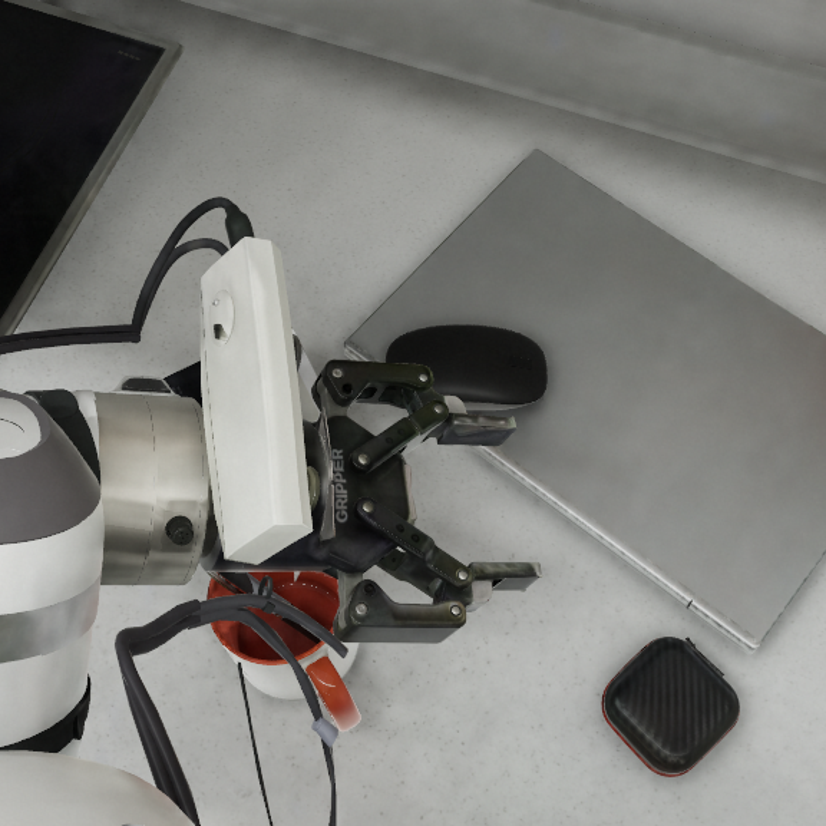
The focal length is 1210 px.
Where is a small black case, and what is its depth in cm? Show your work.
Pixel: (643, 699)
Endpoints: (628, 661), (712, 749)
Span in the image = sqrt((712 - 628)^2 + (749 - 661)^2) = 122 px
Actual span: about 7.4 cm
Depth = focal length * actual span / span in the image = 1210 * 7.4 / 122 = 73.4 cm
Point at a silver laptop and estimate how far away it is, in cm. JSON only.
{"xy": [750, 415], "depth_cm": 85.5}
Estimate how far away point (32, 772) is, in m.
0.242
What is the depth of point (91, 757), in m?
0.768
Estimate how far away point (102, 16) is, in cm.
103.4
